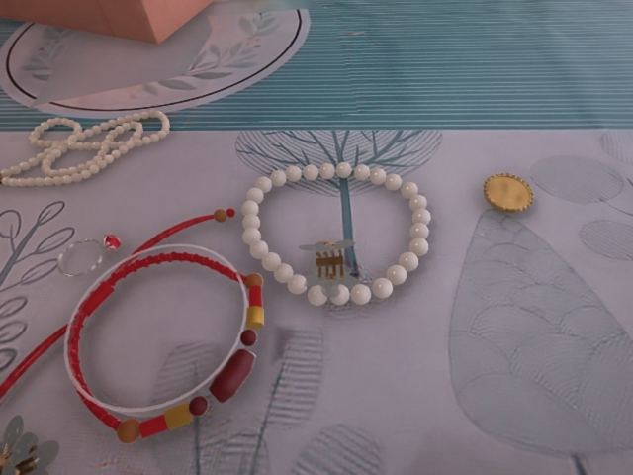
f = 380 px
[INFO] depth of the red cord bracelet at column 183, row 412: 104mm
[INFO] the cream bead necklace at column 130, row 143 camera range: 190mm
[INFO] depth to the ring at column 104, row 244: 148mm
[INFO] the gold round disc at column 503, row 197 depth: 157mm
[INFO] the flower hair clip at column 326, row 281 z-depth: 134mm
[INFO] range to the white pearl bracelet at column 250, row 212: 157mm
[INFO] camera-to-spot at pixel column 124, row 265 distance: 139mm
